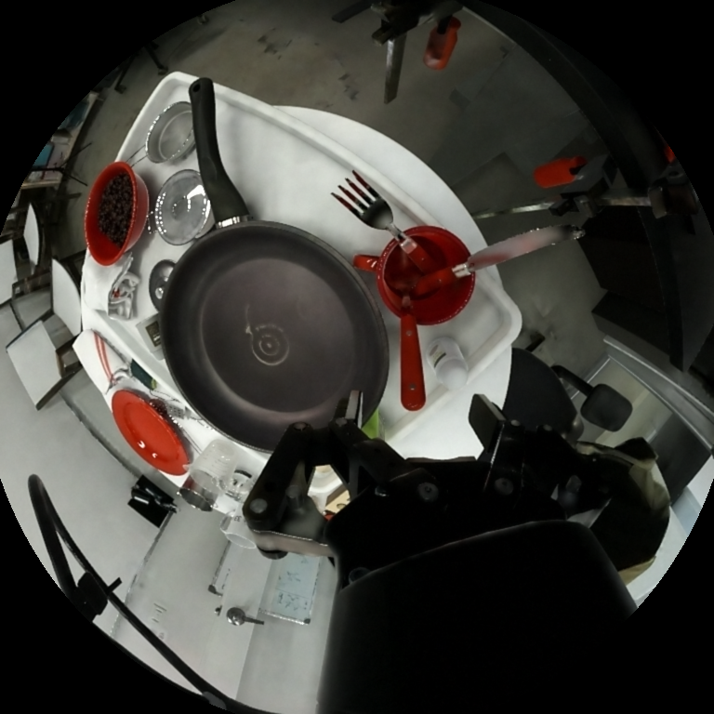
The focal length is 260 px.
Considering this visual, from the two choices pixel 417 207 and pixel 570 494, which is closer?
pixel 570 494

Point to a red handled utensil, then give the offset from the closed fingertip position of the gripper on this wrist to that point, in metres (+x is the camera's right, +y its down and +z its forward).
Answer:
[397, 270], offset (0.005, -0.125, 0.104)

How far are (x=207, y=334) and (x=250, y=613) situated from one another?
1236mm

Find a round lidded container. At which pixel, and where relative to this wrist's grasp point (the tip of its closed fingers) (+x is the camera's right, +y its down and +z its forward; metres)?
(181,213), offset (-0.255, -0.206, 0.066)

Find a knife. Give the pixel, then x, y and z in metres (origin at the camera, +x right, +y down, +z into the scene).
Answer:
(529,238), at (0.128, -0.088, 0.149)

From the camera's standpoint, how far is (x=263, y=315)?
0.32 meters

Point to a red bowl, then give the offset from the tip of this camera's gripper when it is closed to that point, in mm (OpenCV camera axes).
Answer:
[101, 250], offset (-455, -203, 82)

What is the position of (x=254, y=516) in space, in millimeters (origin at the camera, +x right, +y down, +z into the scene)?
(-30, 47, 62)

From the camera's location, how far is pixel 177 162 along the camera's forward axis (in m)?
0.23

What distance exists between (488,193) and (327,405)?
3.344 feet

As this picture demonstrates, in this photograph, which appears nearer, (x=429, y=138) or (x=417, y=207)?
(x=417, y=207)

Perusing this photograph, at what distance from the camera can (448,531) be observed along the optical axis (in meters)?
0.06

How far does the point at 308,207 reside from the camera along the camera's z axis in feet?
0.86

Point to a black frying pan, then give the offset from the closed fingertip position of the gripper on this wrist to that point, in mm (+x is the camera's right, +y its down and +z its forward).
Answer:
(238, 349), offset (-208, -41, 175)

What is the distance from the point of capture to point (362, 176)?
233 millimetres

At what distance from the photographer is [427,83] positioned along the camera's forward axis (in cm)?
60.5

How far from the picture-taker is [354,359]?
33.6cm

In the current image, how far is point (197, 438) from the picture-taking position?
451 millimetres

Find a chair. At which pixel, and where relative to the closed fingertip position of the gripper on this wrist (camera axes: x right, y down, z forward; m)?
(70, 289), offset (-1.437, -0.358, 0.502)

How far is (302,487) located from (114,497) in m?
1.48

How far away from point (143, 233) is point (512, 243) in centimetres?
48.0

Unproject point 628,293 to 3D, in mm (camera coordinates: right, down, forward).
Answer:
(1207, -283, 670)

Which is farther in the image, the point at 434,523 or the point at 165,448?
the point at 165,448
